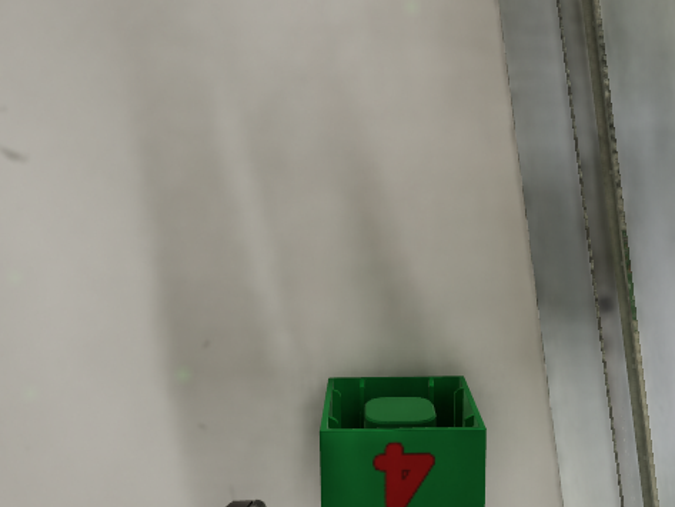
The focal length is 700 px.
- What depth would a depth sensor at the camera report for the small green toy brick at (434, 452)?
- 13.2 centimetres
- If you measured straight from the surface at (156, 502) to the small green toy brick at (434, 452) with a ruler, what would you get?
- 7.6 centimetres
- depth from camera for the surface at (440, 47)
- 15.2 centimetres
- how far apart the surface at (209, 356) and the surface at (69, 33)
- 7.6 centimetres
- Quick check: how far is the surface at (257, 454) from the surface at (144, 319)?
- 4.1 centimetres
